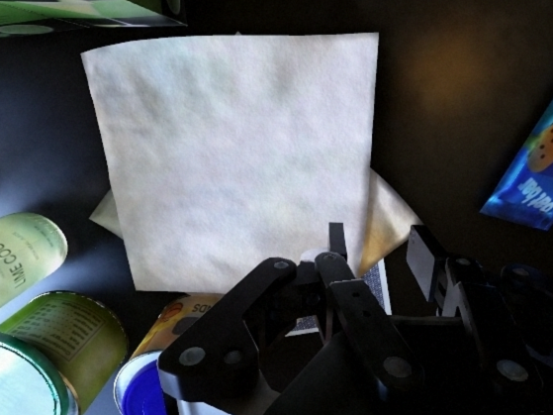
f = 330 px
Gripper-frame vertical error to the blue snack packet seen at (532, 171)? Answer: 1.1 in up.
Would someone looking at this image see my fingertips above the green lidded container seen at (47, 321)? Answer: Yes.
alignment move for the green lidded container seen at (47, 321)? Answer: 8.4 in to the left, 2.9 in down.
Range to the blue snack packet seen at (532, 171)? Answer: 7.7 in.
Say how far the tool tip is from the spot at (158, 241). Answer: 5.9 in.
